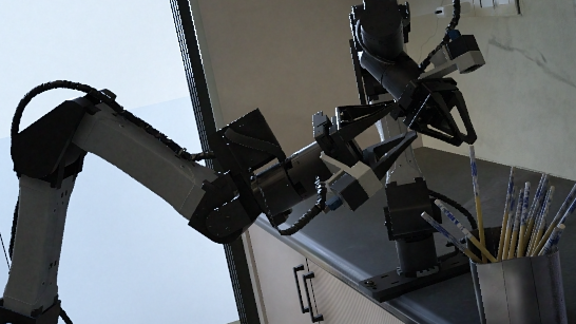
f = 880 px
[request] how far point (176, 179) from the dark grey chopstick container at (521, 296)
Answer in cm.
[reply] 45 cm
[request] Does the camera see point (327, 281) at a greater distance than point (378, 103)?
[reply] Yes
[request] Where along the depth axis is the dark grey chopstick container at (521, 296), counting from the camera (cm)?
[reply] 109 cm
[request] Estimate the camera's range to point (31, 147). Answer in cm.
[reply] 111 cm
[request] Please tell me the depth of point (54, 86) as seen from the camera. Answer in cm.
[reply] 110 cm
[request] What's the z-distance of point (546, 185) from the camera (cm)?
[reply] 121 cm
